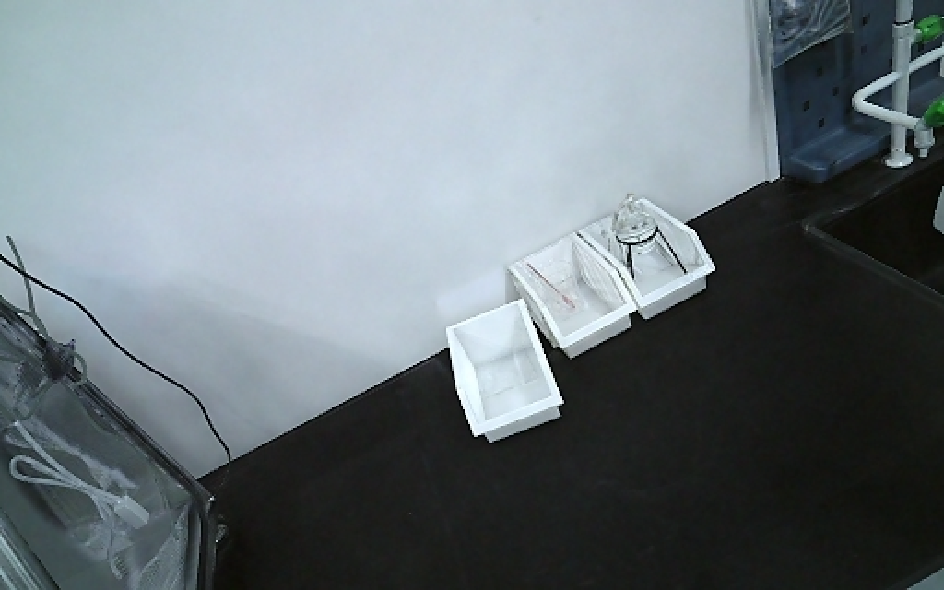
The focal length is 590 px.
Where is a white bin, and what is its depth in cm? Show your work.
Location: (520, 395)
Endpoints: (479, 315), (523, 431)
Span in pixels = sqrt((523 - 479)**2 + (431 - 315)**2) = 124 px
Physical span ~ 23.2 cm
Distance from the camera = focal length * physical span / span in pixels = 590 * 23.2 / 124 = 110.4 cm
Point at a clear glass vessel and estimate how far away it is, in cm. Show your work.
Location: (638, 231)
Endpoints: (617, 206), (648, 237)
Span in pixels = sqrt((648 - 617)**2 + (237 - 206)**2) = 44 px
Physical span ~ 8.5 cm
Distance from the camera = focal length * physical span / span in pixels = 590 * 8.5 / 44 = 114.0 cm
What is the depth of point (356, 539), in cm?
97.9
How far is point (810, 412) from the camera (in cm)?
86.6
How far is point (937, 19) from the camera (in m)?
1.067
